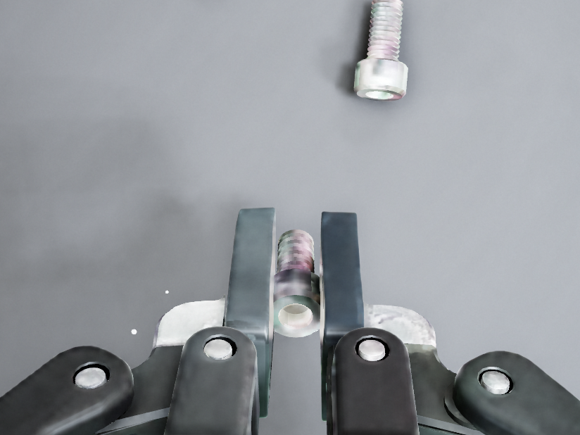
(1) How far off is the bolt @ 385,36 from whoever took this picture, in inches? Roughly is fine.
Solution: Approx. 8 in
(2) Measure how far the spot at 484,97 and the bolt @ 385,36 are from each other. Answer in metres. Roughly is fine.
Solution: Approx. 0.03 m
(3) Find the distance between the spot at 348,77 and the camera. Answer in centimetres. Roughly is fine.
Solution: Approx. 22 cm
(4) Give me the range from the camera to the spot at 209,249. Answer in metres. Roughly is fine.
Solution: Approx. 0.22 m
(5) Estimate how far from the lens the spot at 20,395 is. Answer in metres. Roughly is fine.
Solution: Approx. 0.13 m
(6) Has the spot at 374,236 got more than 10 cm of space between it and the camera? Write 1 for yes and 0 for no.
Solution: 1
